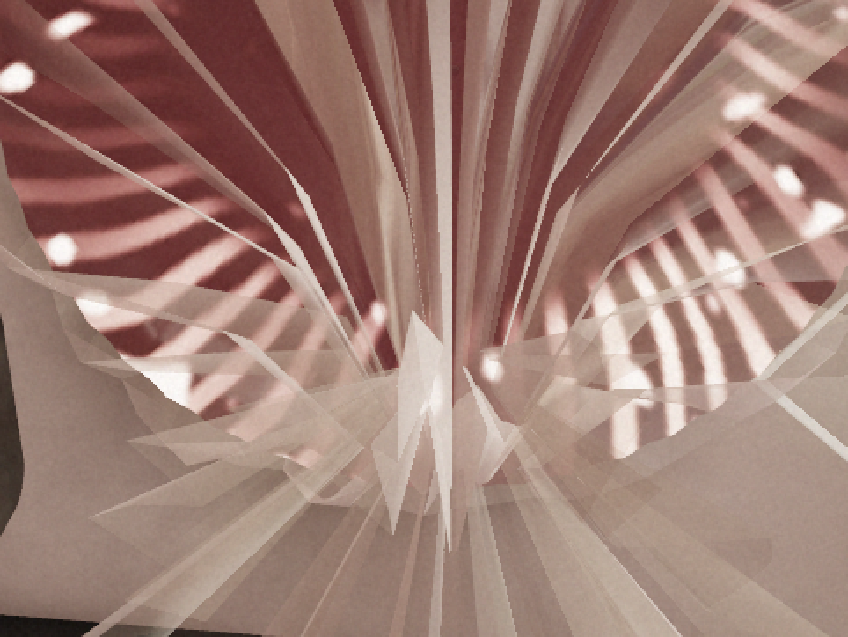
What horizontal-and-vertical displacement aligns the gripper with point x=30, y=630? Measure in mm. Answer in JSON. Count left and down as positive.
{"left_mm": 111, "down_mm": 154}

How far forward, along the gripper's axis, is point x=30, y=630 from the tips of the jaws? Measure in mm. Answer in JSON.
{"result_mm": 137}

